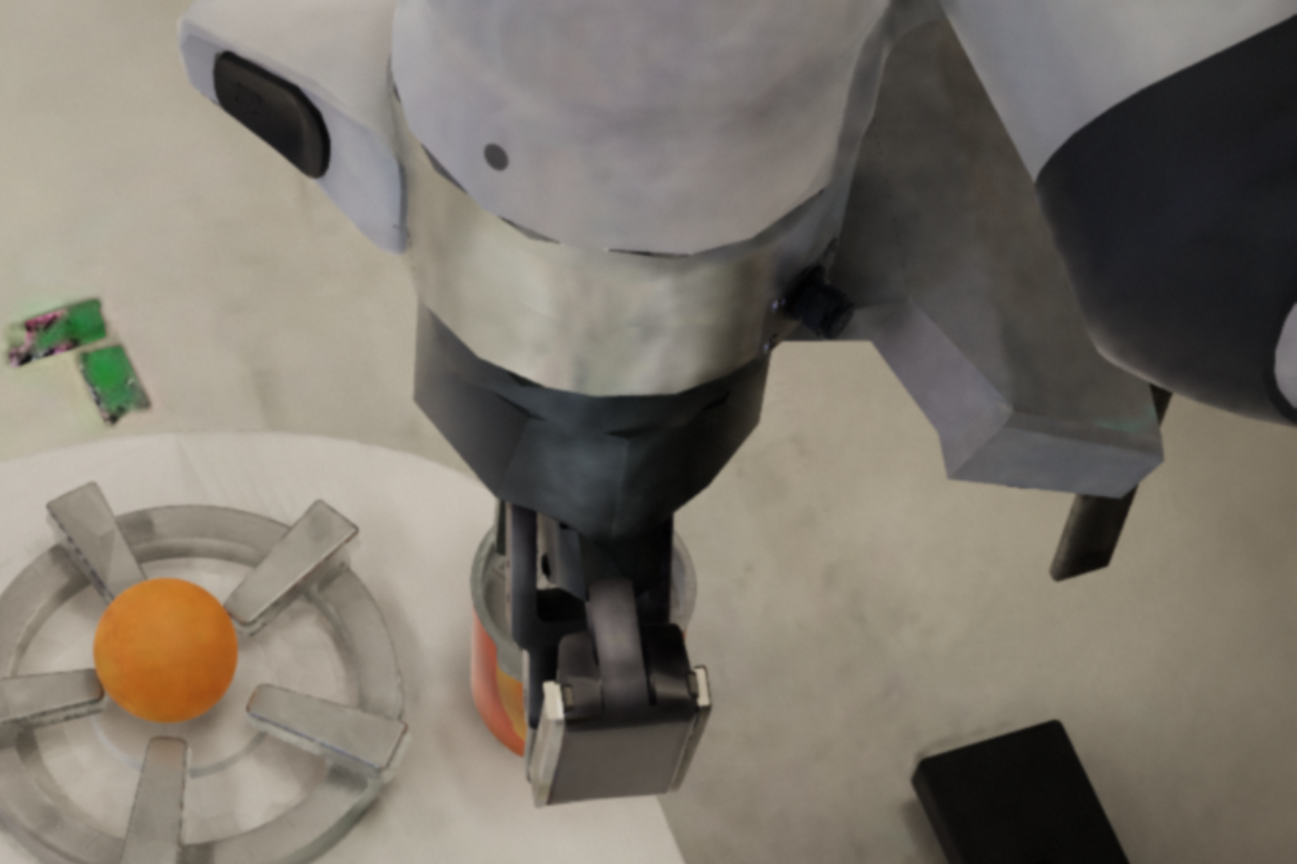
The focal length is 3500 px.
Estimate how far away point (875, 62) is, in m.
0.625
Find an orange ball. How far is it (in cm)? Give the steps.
Location: (191, 666)
Edge pixels: (93, 649), (237, 649)
Size in pixels = 237 - 93 = 144 px
Actual size: about 4.2 cm
Depth = focal length * actual size / size in pixels = 3500 * 4.2 / 144 = 102.1 cm
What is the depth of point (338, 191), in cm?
66.9
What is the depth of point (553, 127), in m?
0.595
